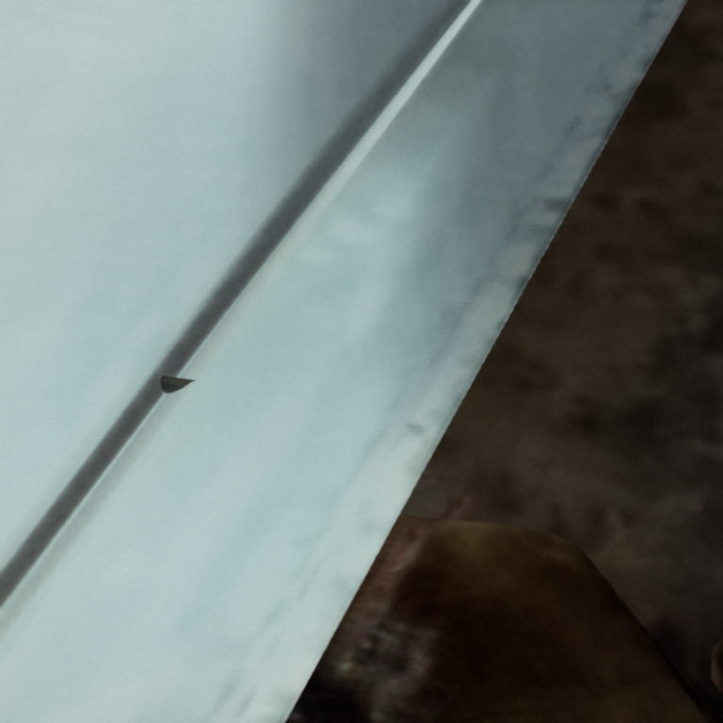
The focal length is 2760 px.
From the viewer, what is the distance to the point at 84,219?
0.61m

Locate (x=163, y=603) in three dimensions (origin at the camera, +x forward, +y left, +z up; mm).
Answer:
(482, 35, -42)

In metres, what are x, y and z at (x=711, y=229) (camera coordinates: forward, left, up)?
(0.931, -0.118, 0.045)

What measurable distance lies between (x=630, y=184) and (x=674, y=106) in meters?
0.05

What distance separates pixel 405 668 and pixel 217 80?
0.545 feet

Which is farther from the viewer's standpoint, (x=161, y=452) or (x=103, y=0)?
(x=103, y=0)

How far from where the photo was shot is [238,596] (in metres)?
0.48

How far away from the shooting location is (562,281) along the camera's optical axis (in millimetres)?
910

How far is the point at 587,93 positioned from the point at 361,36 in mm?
69

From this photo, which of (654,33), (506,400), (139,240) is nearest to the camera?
(139,240)

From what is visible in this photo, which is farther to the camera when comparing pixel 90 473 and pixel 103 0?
pixel 103 0

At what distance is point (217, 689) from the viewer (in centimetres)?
45.9

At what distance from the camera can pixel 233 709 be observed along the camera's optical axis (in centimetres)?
45.4

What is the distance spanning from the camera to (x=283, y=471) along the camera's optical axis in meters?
0.52

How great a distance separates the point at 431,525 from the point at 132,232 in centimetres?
20.0

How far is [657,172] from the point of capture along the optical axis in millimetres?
955

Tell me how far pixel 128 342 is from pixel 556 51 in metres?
0.20

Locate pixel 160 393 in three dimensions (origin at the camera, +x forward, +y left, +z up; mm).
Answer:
(551, 40, -6)

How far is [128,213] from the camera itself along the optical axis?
0.62 metres

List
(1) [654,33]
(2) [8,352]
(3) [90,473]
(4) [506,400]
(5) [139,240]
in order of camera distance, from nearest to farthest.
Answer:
1. (3) [90,473]
2. (2) [8,352]
3. (5) [139,240]
4. (1) [654,33]
5. (4) [506,400]

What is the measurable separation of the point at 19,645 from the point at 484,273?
16.6 centimetres

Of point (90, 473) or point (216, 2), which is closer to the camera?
point (90, 473)

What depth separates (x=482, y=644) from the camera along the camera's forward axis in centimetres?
74.1
